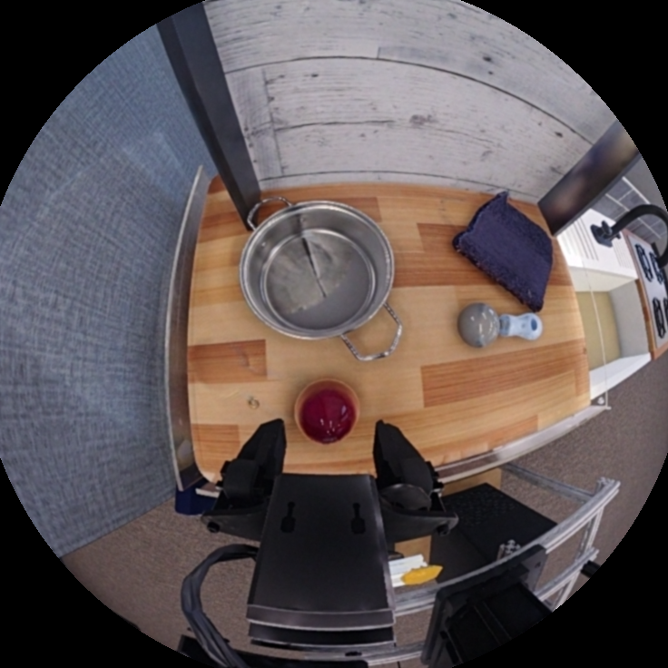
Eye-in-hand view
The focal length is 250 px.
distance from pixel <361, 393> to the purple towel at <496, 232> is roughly 184 mm
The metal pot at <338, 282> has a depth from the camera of 175 mm.
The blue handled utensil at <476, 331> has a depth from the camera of 154 mm.
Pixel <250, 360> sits 165 mm from the camera.
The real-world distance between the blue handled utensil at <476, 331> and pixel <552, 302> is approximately 124 mm.
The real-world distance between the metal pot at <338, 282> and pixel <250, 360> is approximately 84 mm.
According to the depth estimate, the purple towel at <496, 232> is 176 mm from the camera.
